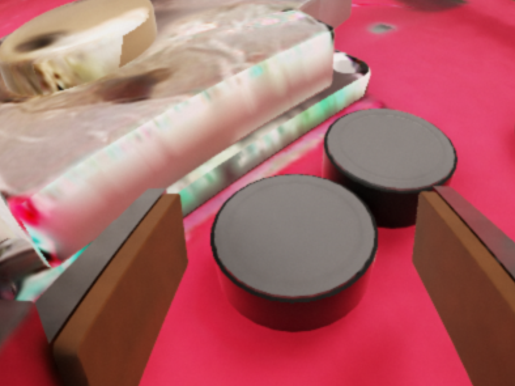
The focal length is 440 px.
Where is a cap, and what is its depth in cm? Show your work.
Pixel: (311, 254)
Edge pixels: (213, 253), (376, 253)
Size in pixels = 376 - 213 = 163 px
True size ≈ 3.2 cm
Depth = focal length · true size / size in pixels = 440 · 3.2 / 163 = 8.6 cm
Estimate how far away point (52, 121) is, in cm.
8.7
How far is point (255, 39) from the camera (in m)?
0.110
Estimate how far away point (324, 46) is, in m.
0.117
